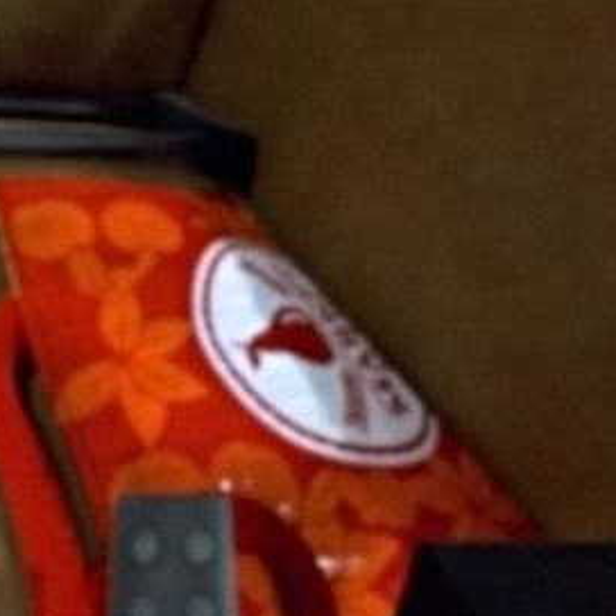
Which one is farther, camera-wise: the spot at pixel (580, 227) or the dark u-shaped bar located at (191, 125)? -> the dark u-shaped bar located at (191, 125)
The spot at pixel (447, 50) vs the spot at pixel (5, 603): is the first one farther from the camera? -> yes
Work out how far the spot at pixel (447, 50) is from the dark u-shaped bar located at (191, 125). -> 21.0 cm
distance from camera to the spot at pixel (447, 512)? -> 29.5 cm
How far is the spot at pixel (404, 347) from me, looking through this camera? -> 37.6 cm
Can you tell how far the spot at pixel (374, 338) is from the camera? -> 39.3 cm
